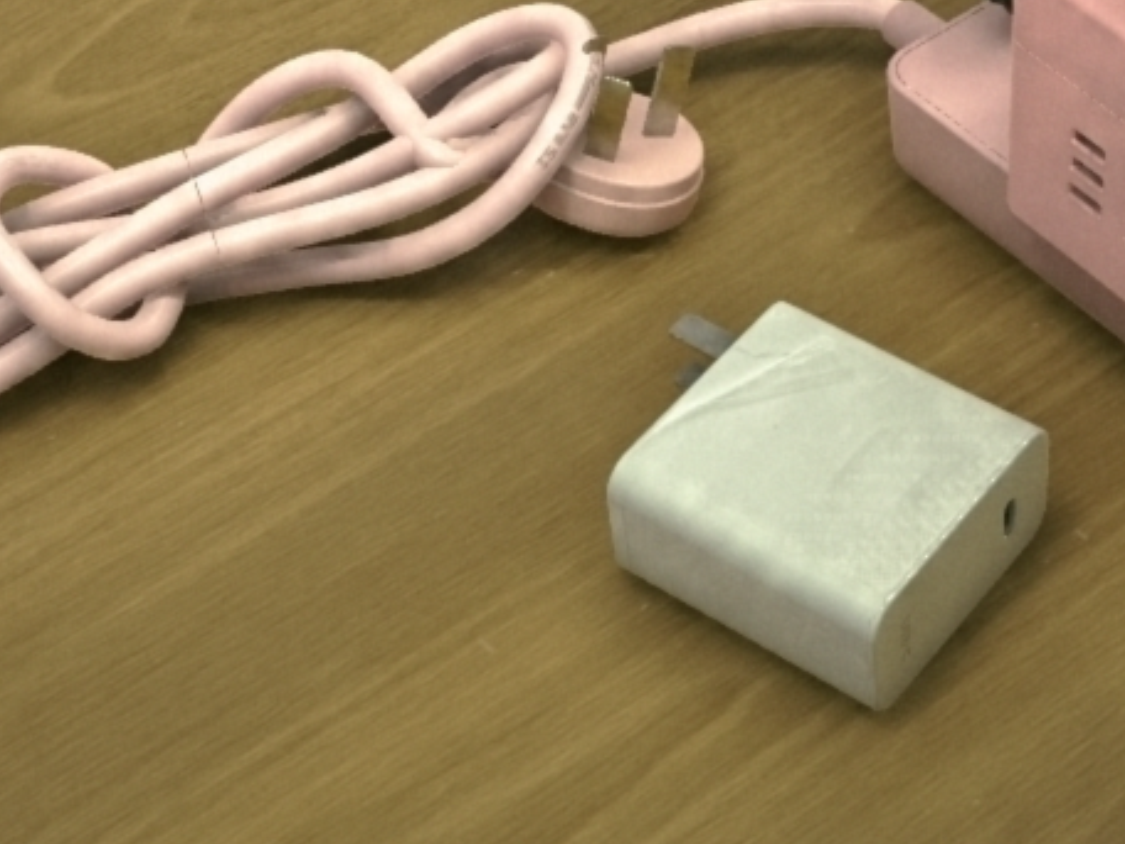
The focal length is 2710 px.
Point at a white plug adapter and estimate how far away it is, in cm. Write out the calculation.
Location: (869, 457)
Endpoints: (659, 419), (991, 585)
Span in the image = sqrt((991 - 659)^2 + (585 - 419)^2) = 371 px
Actual span ≈ 6.3 cm
Depth = focal length * actual span / span in the image = 2710 * 6.3 / 371 = 46.0 cm
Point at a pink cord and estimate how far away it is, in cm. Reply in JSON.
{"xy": [563, 112], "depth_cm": 51.0}
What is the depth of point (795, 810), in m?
0.44
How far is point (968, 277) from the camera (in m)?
0.52
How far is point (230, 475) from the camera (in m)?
0.49
